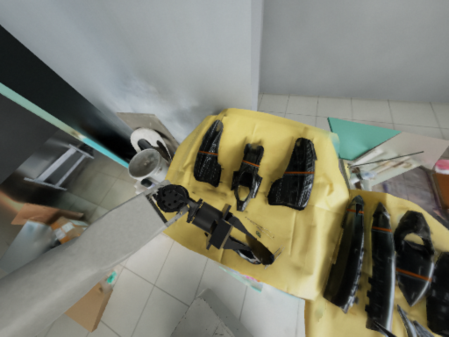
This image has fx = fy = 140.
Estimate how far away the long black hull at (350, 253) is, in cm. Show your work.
Real span ≈ 30.9 cm
Edge pixels: (337, 306), (363, 205)
Span in the image = √((363 - 337)² + (306 - 205)²) = 104 px
Distance = focal length · real span / span in the image = 140 · 30.9 / 104 = 41.6 cm
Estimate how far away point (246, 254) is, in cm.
43.8
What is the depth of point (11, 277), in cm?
20.5
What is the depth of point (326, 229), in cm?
45.8
